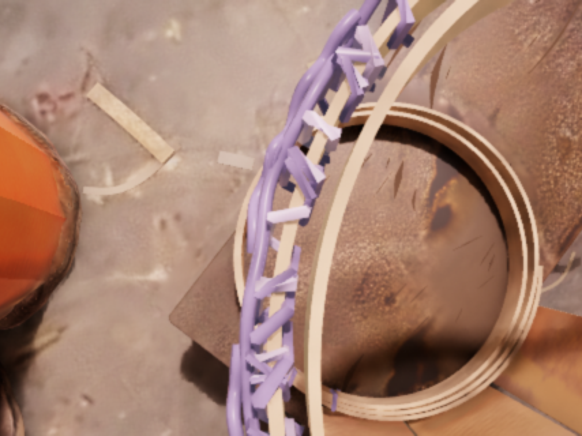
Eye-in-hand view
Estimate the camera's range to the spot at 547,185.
394 mm.
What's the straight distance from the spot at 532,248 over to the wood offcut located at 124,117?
314 mm.
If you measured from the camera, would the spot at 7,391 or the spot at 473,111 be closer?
The spot at 473,111.
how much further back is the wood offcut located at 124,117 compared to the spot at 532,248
124 mm.
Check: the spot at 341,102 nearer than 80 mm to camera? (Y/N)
N.
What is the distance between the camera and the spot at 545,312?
351 mm.
